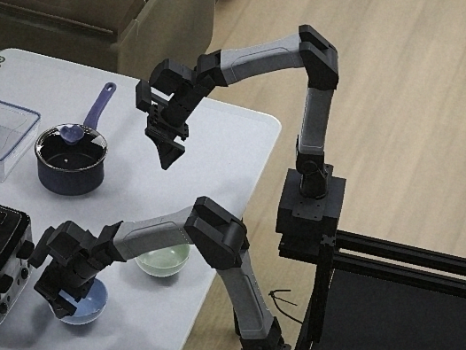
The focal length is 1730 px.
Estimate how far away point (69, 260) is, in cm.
356.3
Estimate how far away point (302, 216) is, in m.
3.983
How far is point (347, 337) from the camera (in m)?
3.892
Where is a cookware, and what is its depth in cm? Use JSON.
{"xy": [79, 141], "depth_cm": 404.4}
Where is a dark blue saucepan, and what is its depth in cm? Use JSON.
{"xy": [76, 184], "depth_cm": 402.7}
